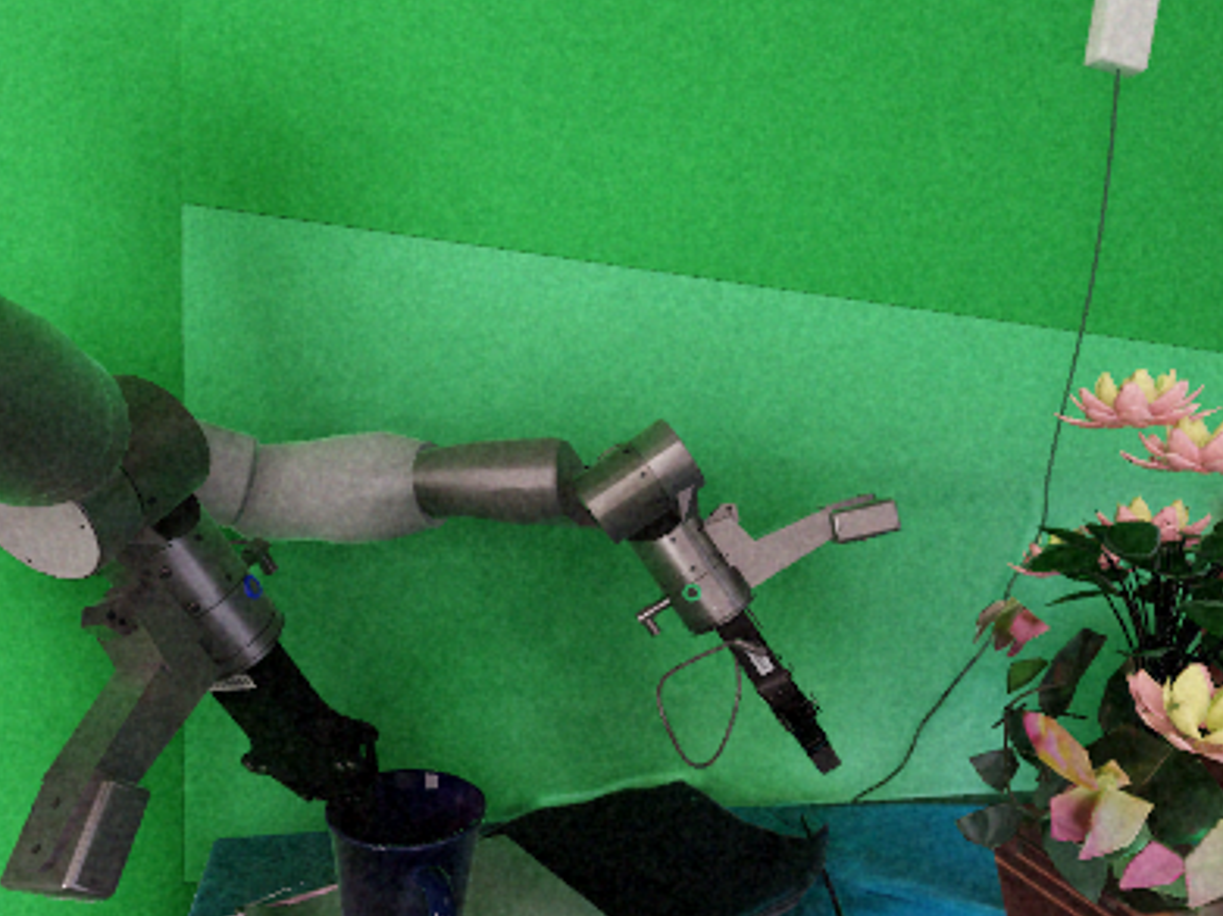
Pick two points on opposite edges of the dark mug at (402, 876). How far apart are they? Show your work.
Real span ≈ 7.8 cm
Edge pixels: (338, 876), (471, 876)
Span in pixels = 471 - 338 = 133 px
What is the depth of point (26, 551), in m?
0.320
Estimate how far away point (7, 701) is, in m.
0.688
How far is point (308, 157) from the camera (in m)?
0.676
